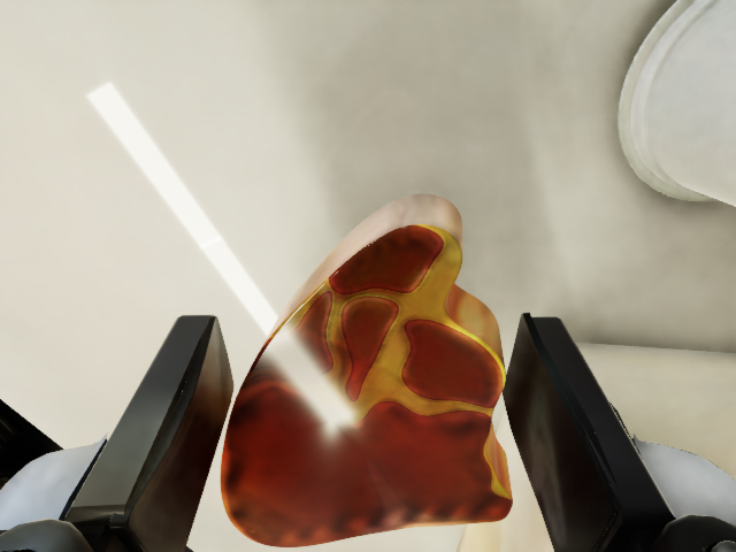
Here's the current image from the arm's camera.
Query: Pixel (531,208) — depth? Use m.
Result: 0.117 m.
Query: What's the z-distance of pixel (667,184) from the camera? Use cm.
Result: 10.6 cm.
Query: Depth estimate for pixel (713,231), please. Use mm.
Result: 120 mm.
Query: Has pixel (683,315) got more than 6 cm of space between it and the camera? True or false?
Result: True.
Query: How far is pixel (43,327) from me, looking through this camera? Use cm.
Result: 14.1 cm.
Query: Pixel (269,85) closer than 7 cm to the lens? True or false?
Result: False.
